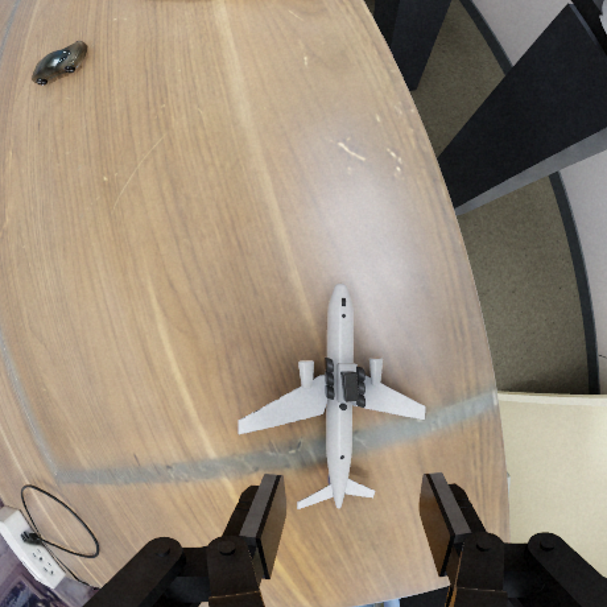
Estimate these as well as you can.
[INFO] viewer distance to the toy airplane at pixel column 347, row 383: 17.9 centimeters.
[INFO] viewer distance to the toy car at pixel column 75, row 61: 20.4 centimeters.
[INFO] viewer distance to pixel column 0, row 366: 26.4 centimeters.
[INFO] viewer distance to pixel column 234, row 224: 20.8 centimeters.
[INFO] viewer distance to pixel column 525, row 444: 89.0 centimeters.
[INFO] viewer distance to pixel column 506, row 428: 96.5 centimeters.
